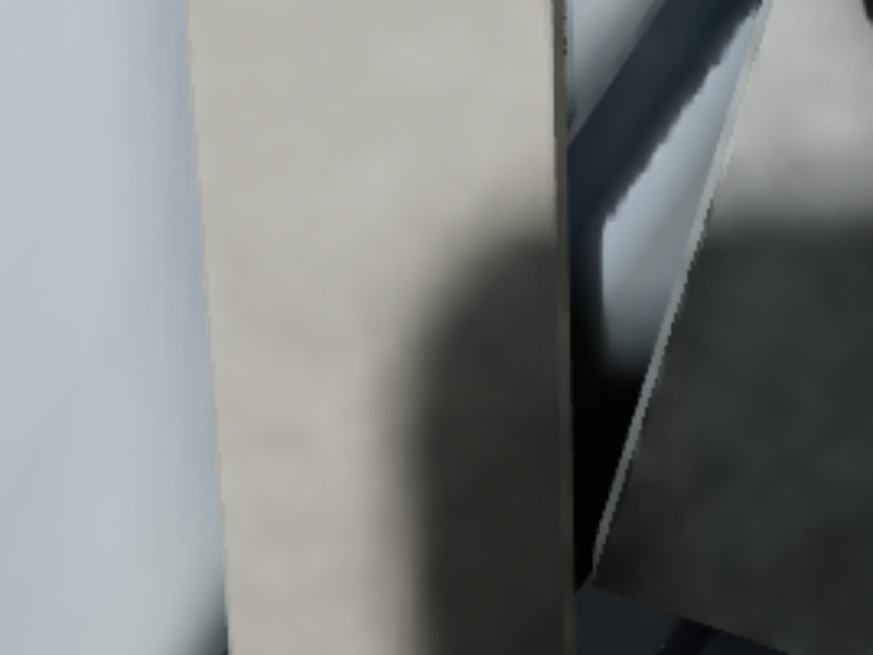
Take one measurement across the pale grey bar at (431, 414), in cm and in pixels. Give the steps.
True size ≈ 1.2 cm
Edges: (212, 419), (569, 411)
Size in pixels = sqrt((569 - 212)^2 + (419 - 411)^2) = 357 px
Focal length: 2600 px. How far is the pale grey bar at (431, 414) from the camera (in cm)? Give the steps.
Depth = focal length * true size / size in pixels = 2600 * 1.2 / 357 = 8.7 cm
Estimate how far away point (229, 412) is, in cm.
8.8
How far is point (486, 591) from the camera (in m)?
0.090
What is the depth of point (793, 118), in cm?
8.4
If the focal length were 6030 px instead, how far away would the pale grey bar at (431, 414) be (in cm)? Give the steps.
Depth = focal length * true size / size in pixels = 6030 * 1.2 / 357 = 20.3 cm
